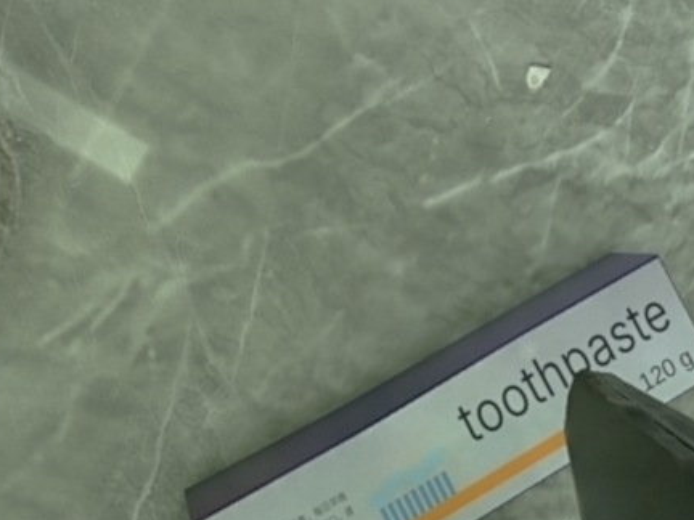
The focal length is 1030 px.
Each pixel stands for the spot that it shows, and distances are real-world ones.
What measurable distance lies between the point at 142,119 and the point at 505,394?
0.162 m

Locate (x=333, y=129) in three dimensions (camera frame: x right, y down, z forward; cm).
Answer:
(-0.5, -5.0, 39.0)

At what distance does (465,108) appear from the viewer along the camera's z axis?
402 millimetres

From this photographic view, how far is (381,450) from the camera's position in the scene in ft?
1.167

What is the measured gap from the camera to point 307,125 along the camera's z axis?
0.388 metres

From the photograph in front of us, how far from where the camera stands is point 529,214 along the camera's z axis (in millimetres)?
408

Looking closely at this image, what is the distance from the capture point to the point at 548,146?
16.13 inches

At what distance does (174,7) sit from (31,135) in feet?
0.231

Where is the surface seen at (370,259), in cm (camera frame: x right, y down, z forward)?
(0.9, -0.1, 39.4)

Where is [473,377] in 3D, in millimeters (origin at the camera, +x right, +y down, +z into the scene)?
(43, 40, 362)

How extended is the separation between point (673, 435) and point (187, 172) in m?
0.283

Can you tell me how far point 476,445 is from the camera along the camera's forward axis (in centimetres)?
36.1

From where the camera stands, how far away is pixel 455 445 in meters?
0.360

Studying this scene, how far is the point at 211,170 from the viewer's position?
1.248 ft

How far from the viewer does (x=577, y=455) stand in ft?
0.478
